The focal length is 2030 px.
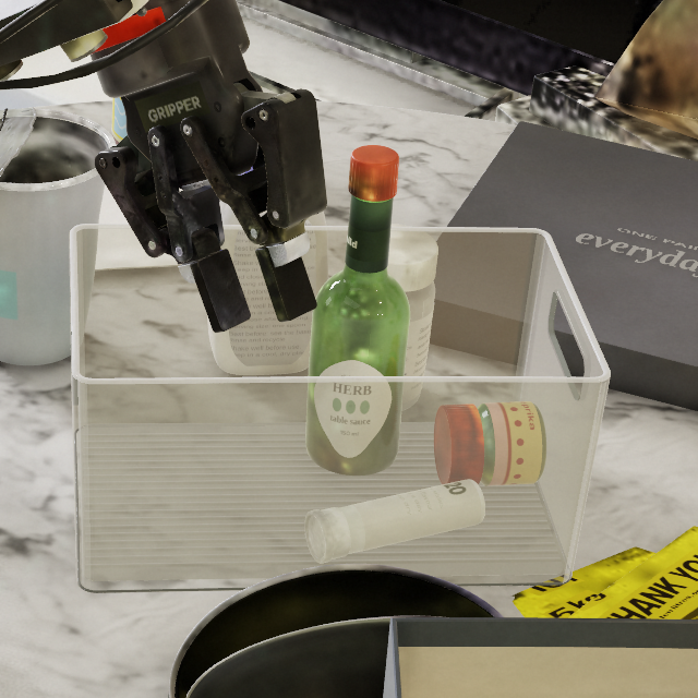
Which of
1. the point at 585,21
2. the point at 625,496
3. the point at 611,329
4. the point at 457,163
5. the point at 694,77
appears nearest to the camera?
the point at 625,496

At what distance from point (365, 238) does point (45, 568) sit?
229 mm

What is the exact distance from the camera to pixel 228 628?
3.030 ft

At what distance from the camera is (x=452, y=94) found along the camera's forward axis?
6.153 feet

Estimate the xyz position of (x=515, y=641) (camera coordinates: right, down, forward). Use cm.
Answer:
(6.6, 11.7, 81.1)

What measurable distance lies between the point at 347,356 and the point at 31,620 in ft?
0.686

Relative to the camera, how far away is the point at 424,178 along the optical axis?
1405 millimetres

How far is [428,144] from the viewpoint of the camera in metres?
1.452

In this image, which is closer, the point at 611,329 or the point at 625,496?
the point at 625,496

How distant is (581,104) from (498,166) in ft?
1.211

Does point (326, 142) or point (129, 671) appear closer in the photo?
point (129, 671)

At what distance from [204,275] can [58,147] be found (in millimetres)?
217

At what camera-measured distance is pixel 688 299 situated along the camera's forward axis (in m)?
1.218

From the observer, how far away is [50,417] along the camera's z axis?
111.7cm

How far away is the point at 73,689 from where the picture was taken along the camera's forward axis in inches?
36.51

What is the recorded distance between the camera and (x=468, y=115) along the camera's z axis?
5.894 ft

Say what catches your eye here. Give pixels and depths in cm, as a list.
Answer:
- green sauce bottle (347,338): 103.5 cm

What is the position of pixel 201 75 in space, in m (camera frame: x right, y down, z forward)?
(-0.068, -0.126, 0.937)
